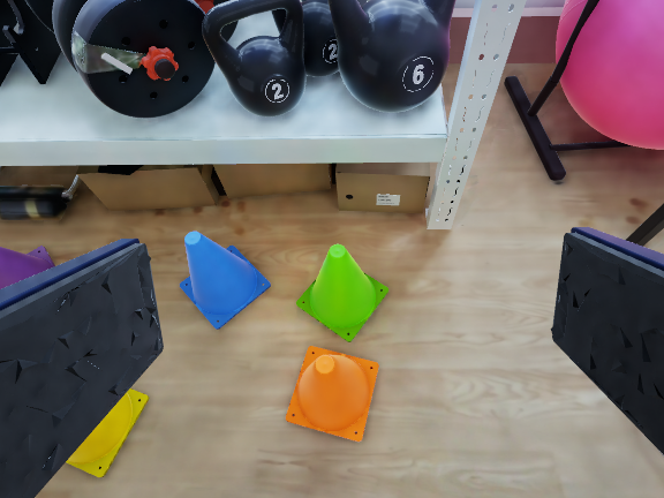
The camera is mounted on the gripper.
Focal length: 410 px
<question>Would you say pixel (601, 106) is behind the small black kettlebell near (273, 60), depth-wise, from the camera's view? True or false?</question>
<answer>true</answer>
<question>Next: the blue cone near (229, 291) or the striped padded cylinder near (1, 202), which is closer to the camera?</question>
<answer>the blue cone</answer>
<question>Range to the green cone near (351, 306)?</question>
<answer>roughly 698 mm</answer>
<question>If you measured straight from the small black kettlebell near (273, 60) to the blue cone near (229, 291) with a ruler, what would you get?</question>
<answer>roughly 387 mm</answer>
